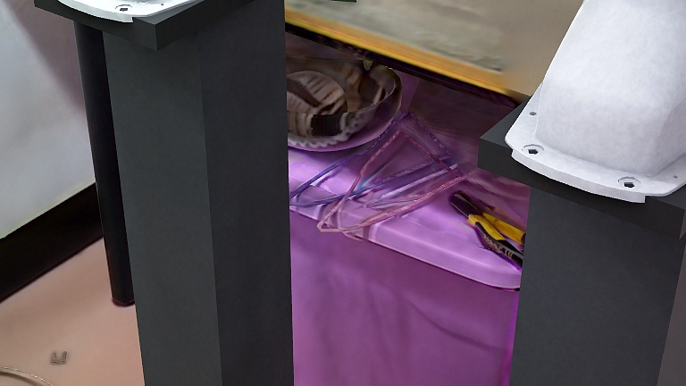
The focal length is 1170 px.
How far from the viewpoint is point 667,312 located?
3.217 ft

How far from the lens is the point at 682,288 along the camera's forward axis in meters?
0.982

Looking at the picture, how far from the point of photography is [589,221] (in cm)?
98.6

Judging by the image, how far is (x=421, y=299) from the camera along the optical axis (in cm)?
159.3

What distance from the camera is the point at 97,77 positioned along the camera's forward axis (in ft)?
6.002

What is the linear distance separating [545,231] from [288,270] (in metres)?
0.517

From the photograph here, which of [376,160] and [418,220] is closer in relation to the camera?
[418,220]

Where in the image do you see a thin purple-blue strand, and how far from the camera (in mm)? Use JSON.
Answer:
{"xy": [345, 161], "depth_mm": 1648}

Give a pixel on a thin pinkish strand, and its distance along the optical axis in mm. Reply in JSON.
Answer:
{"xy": [330, 230], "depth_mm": 1489}

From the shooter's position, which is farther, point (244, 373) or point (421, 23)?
point (244, 373)

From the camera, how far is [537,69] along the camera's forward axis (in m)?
1.262

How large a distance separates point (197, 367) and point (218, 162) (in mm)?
308

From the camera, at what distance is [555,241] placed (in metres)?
1.018

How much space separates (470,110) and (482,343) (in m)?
0.398

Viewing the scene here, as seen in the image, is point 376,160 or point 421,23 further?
point 376,160

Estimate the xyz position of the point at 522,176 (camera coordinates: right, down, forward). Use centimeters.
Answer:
(14.0, -1.3, 91.4)

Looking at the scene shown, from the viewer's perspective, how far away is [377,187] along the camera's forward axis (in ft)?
5.286

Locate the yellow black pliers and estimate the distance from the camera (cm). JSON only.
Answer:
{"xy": [492, 228], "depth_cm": 149.2}

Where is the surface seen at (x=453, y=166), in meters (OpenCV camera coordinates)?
(0.155, -0.037, 1.645)

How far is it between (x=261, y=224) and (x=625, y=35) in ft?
2.025
